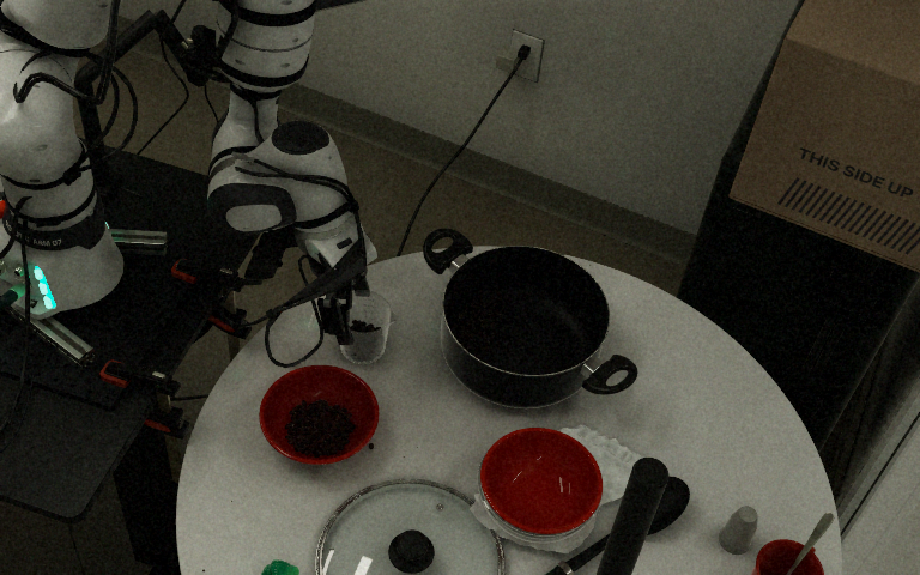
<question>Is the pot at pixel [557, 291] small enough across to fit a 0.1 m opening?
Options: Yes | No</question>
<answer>No</answer>
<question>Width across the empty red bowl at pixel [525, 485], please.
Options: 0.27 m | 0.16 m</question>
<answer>0.16 m</answer>
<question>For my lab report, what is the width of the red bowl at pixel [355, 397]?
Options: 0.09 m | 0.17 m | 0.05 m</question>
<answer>0.17 m</answer>
